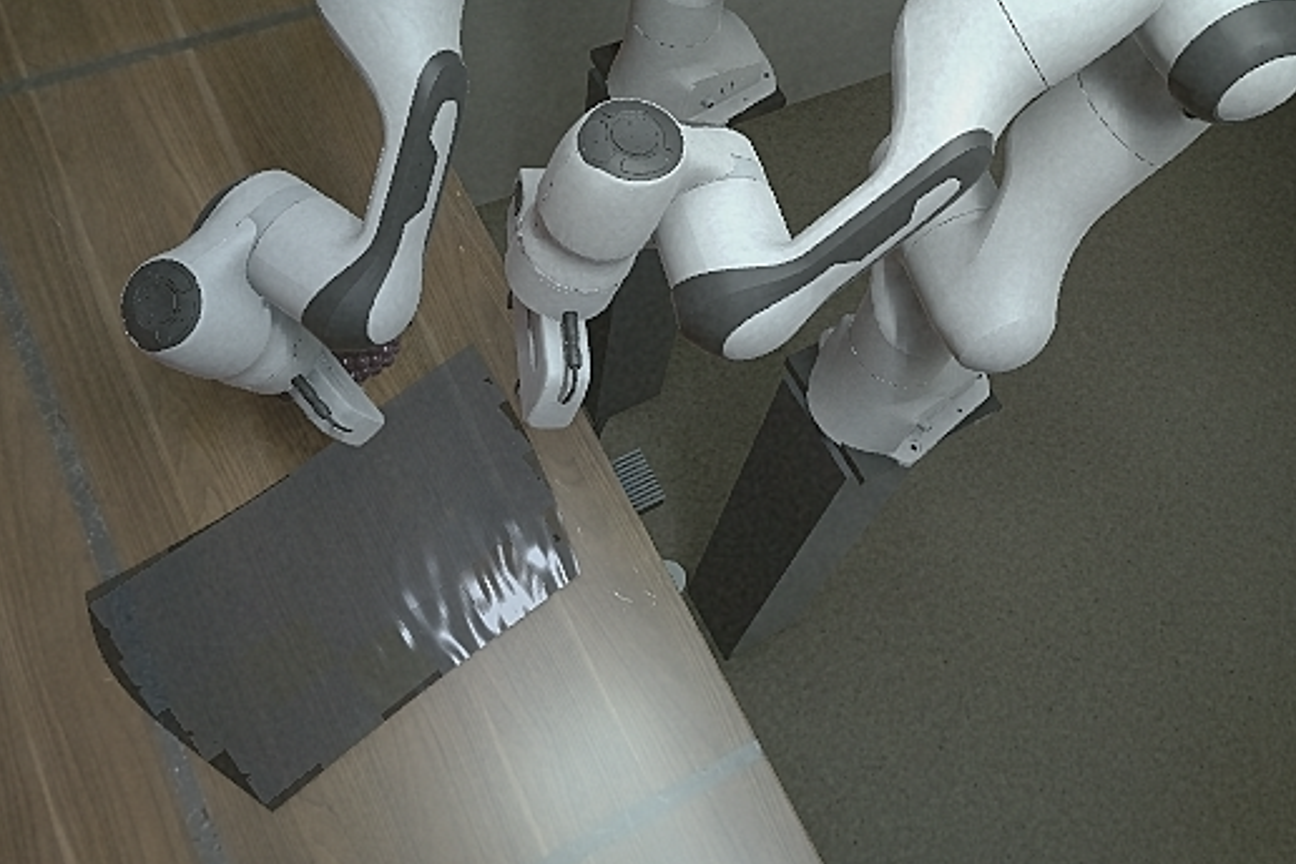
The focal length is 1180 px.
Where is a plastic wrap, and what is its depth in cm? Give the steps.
Position in the image: (282, 629)
Endpoints: (274, 482), (412, 698)
Size in pixels = √((412 − 274)² + (698 − 482)²) = 256 px
Physical size ≈ 26.0 cm
Distance from the camera = focal length × physical size ÷ size in pixels = 1180 × 26.0 ÷ 256 = 119.8 cm
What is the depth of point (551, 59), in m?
2.16
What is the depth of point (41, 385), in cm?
118.8
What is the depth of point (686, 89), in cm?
144.7
